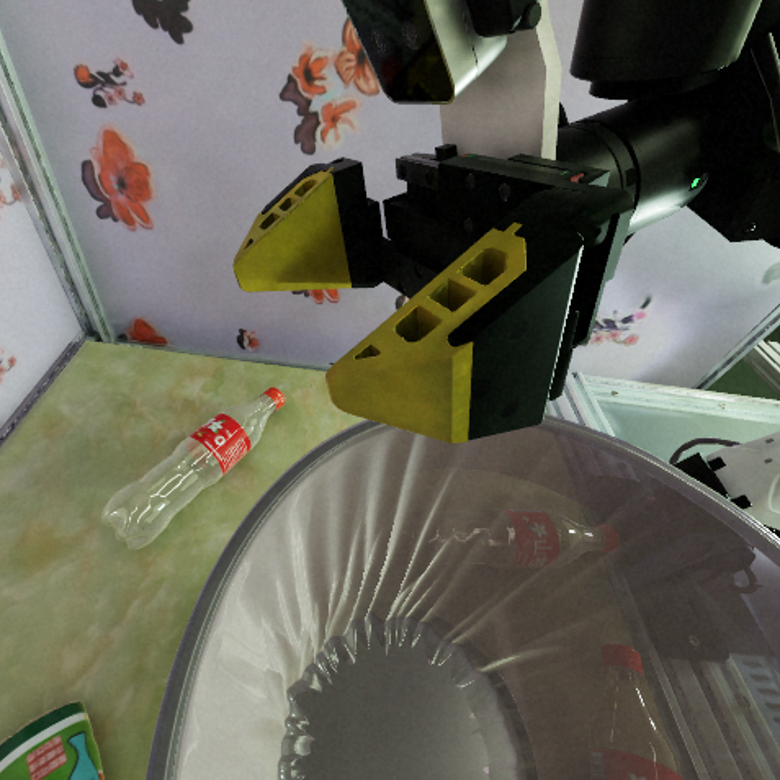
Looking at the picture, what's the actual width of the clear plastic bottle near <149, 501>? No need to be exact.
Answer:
about 6 centimetres
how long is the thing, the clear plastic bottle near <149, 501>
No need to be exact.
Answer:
about 23 centimetres
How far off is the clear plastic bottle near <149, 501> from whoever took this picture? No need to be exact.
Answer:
about 39 centimetres
